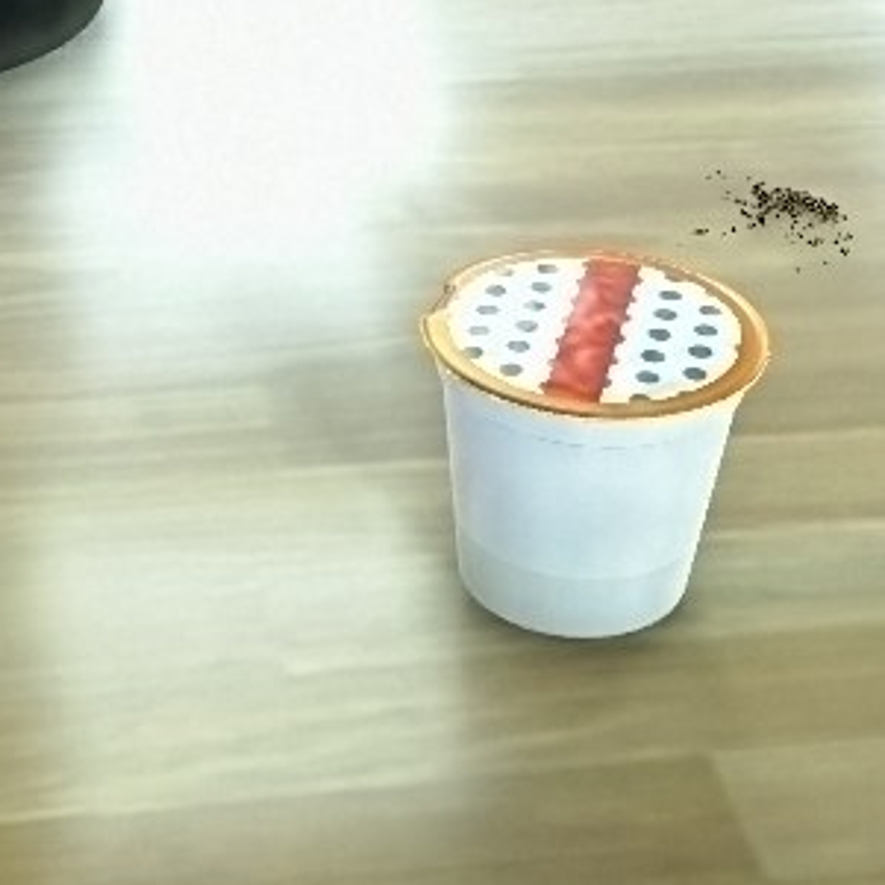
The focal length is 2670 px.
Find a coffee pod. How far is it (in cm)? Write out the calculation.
Pixel: (577, 530)
Edges: (495, 614), (626, 250)
Size in pixels = sqrt((626 - 495)**2 + (614 - 250)**2) = 387 px
True size ~ 5.9 cm
Distance from the camera = focal length * true size / size in pixels = 2670 * 5.9 / 387 = 40.7 cm
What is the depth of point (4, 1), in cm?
55.7
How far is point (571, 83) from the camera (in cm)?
57.4
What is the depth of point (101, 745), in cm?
37.2
